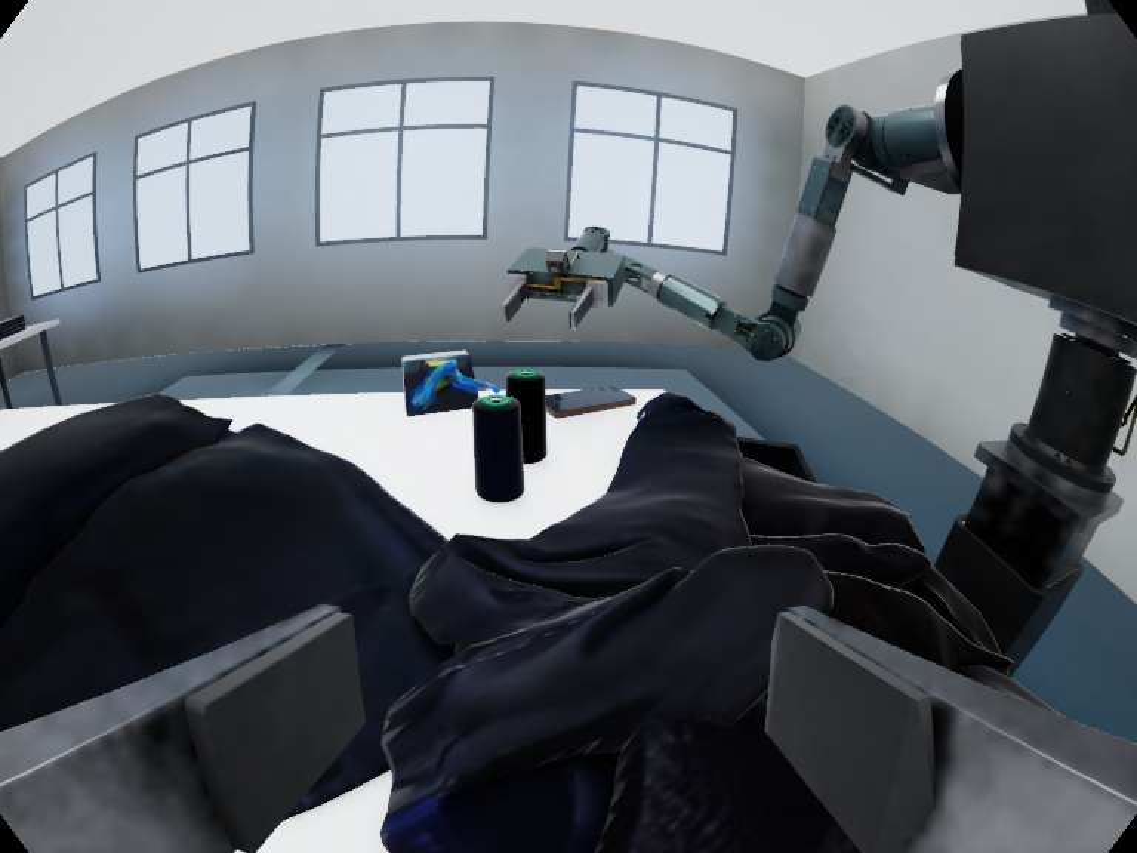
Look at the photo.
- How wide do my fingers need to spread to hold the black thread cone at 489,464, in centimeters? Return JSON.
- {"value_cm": 5.0}
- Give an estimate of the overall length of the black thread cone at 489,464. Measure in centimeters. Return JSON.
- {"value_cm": 11.4}
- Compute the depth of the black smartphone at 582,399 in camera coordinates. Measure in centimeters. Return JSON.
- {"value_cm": 77.7}
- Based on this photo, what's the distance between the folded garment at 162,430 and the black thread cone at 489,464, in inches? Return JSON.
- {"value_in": 18.4}
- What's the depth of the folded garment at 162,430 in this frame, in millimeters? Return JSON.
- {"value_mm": 473}
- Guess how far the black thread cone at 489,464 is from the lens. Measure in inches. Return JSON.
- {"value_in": 18.9}
